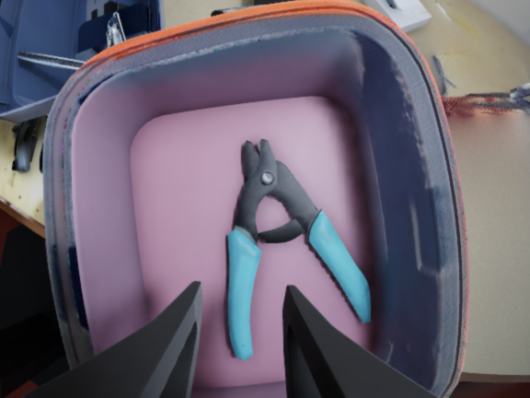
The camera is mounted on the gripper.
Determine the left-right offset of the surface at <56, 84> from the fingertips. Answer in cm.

left 22.7 cm

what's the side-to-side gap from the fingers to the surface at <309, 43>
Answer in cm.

right 3.1 cm

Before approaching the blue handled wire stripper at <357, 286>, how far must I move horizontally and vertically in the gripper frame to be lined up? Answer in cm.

right 7.3 cm, down 4.8 cm

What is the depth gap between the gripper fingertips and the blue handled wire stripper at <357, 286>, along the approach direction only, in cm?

5.3 cm

